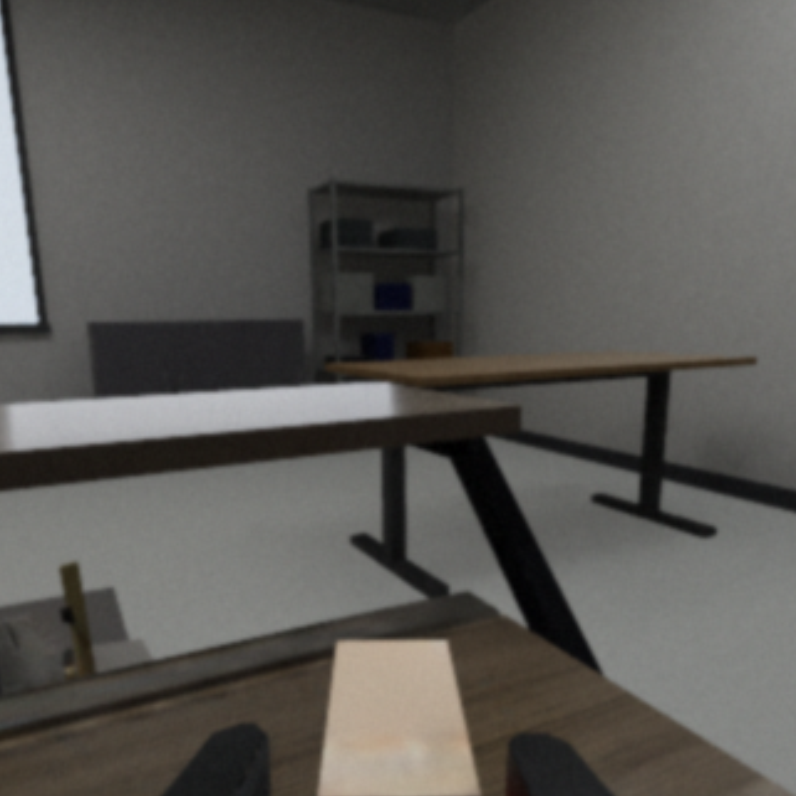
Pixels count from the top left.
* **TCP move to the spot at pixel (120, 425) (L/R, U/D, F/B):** left: 12.9 centimetres, up: 4.1 centimetres, forward: 20.4 centimetres
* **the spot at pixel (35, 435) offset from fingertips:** left: 15.8 centimetres, up: 4.1 centimetres, forward: 17.8 centimetres
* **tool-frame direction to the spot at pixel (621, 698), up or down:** down
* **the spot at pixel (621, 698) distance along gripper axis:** 17.0 centimetres
